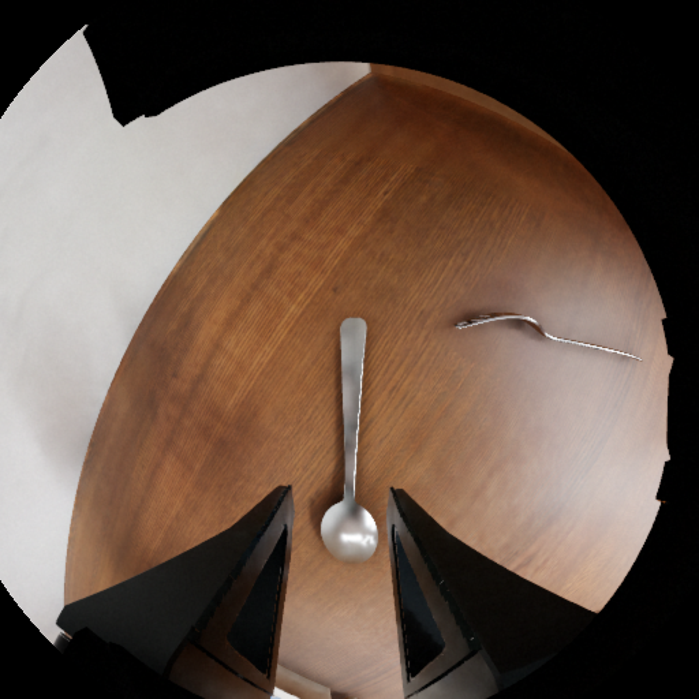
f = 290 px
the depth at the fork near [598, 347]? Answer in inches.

6.5 in

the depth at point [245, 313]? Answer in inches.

8.7 in

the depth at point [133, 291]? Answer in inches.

8.3 in

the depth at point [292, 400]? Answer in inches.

8.1 in

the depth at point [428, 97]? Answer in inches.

9.4 in

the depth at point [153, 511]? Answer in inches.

8.1 in

